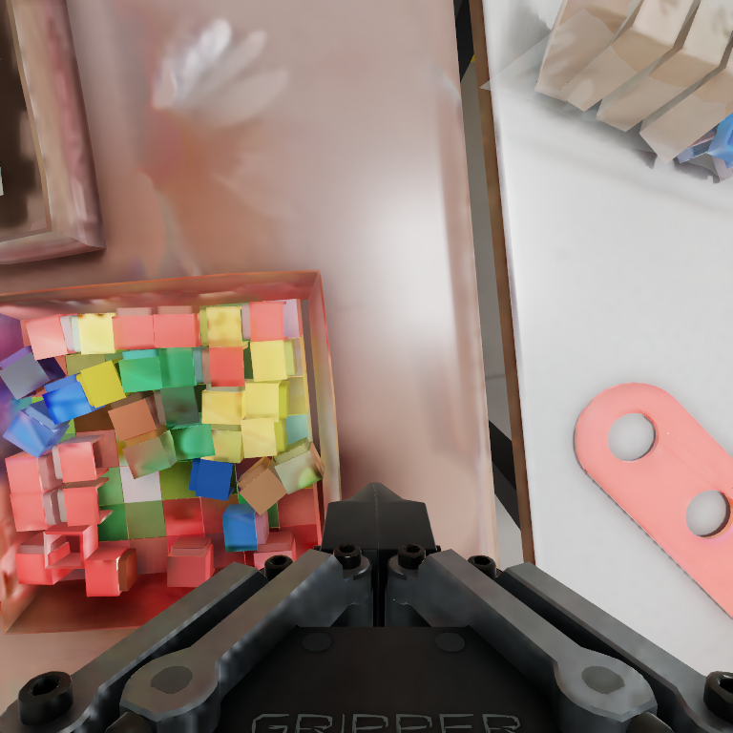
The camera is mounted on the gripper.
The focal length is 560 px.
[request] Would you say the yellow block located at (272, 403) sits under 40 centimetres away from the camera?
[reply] Yes
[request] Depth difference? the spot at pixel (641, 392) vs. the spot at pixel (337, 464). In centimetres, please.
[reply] 4.1
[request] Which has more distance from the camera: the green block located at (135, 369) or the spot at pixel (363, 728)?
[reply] green block located at (135, 369)
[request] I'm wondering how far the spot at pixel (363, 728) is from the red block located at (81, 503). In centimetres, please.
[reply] 18.5
